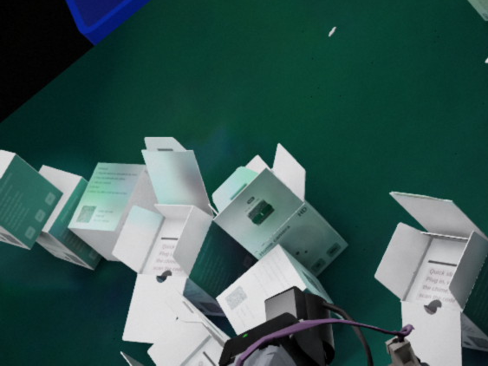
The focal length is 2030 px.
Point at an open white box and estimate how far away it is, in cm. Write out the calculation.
Position in the image: (427, 276)
Edges: (402, 318), (486, 236)
Apparent size = sqrt((486 - 402)**2 + (318 - 236)**2) = 117 px
True size ~ 13.1 cm
Distance from the camera = focal length * true size / apparent size = 2030 * 13.1 / 117 = 227.3 cm
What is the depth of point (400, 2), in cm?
263.5
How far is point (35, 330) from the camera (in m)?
2.693
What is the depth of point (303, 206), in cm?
238.6
